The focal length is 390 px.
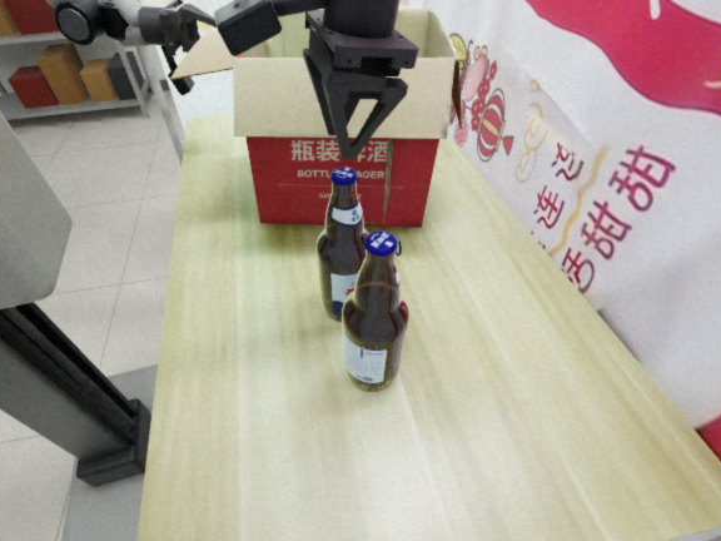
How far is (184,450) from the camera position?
1.376 feet

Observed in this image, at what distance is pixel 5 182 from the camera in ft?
1.34

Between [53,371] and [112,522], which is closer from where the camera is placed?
[53,371]

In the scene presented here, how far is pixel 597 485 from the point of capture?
16.37 inches

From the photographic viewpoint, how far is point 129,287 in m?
1.53

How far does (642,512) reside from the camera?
0.40m

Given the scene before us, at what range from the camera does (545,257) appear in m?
0.64

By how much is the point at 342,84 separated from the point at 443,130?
23.7cm

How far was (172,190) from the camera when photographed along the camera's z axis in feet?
6.50

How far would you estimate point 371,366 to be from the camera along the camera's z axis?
42.3 centimetres

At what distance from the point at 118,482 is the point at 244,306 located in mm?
678

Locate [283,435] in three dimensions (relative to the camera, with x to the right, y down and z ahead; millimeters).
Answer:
(-89, 187, 435)

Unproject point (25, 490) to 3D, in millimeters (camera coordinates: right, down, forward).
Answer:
(-942, 617, 1020)

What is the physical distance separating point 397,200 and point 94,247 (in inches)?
64.73

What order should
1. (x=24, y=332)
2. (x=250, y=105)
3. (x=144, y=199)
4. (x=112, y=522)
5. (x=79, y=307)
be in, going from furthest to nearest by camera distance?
(x=144, y=199) > (x=79, y=307) > (x=112, y=522) > (x=24, y=332) > (x=250, y=105)

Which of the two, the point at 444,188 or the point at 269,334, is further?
the point at 444,188

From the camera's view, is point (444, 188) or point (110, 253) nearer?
point (444, 188)

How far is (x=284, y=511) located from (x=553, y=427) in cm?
30.8

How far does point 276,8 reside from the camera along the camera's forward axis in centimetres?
27.5

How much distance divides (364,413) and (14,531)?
1.17 m

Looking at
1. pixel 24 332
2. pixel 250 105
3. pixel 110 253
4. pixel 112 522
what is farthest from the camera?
pixel 110 253

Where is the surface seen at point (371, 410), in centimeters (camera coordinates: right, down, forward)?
(1.1, 16.4, 45.9)

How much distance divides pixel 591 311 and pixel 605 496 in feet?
0.80
